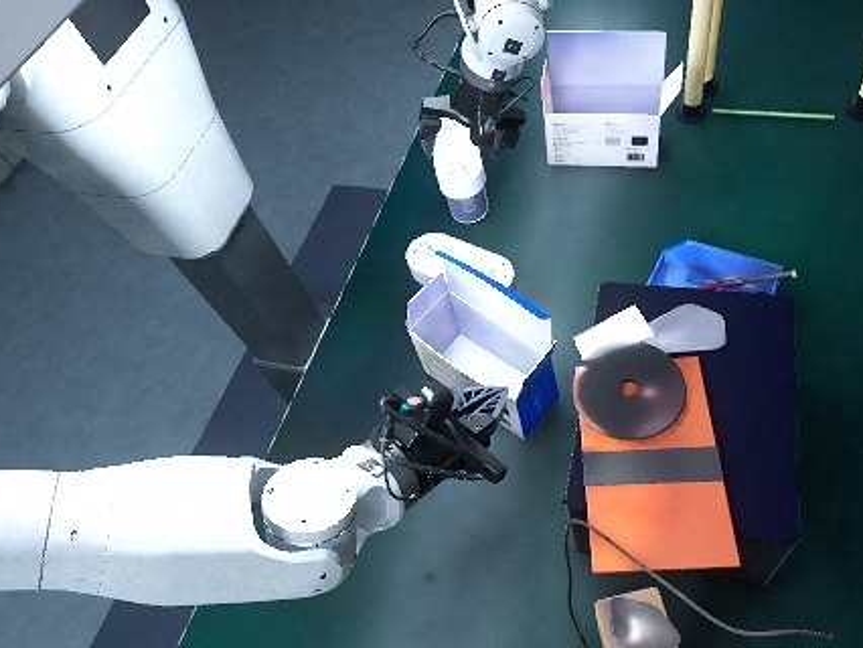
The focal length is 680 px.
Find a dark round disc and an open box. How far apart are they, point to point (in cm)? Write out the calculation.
Dark round disc: pixel (610, 418), depth ≈ 66.6 cm
Open box: pixel (596, 73), depth ≈ 103.2 cm
Gap across the image ≈ 47.3 cm
Depth gap = 103.2 - 66.6 = 36.6 cm
Straight-line distance = √(gap across the image² + depth gap²) = √(47.3² + 36.6²) = 59.8 cm
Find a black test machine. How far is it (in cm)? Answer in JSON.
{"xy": [758, 428], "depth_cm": 64.7}
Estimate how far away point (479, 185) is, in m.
1.00
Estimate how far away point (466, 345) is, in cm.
93.5
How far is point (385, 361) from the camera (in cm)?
94.5
